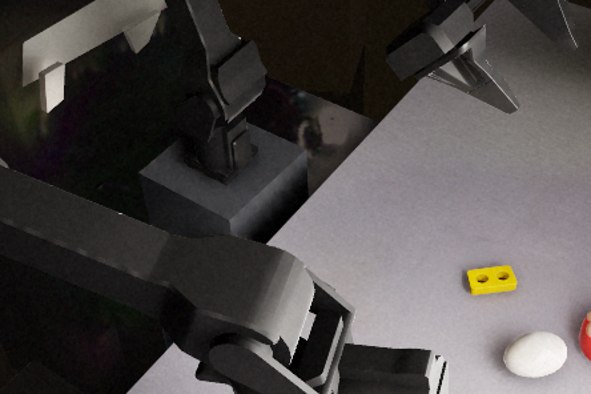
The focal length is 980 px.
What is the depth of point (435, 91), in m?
1.168
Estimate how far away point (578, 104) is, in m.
1.119
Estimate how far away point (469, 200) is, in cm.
105.0
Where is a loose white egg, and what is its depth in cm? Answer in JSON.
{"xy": [533, 353], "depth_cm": 87.3}
